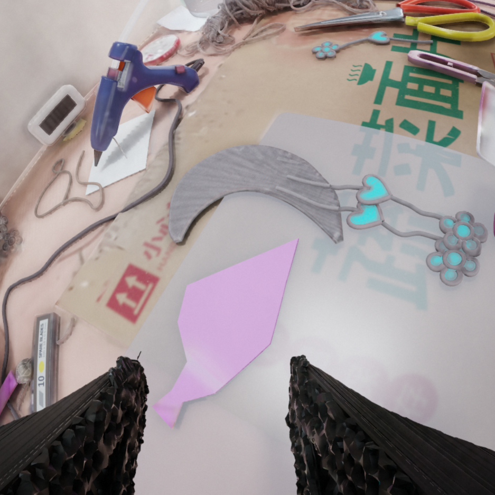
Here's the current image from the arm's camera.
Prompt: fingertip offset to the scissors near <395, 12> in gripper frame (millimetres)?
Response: 198 mm to the right / 218 mm up / 276 mm forward

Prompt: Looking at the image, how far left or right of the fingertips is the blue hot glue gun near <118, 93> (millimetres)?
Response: 96 mm to the left

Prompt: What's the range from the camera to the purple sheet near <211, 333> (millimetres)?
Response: 202 mm

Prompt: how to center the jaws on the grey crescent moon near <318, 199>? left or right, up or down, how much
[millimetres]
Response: 66 mm to the right / 21 mm up

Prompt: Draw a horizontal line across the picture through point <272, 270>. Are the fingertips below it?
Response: Yes

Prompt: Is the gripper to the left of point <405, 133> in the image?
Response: Yes

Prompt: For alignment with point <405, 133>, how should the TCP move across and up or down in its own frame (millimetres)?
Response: 143 mm to the right / 71 mm up

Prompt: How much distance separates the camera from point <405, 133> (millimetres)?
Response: 218 mm

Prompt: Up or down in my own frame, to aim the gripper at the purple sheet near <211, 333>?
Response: Down

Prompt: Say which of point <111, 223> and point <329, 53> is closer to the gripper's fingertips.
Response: Point <111, 223>

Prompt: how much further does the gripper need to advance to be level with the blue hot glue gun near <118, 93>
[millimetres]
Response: 256 mm

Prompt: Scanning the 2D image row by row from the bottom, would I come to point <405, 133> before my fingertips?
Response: No

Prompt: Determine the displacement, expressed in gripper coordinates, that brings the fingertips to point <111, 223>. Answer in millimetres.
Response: 94 mm to the left / 14 mm down / 212 mm forward

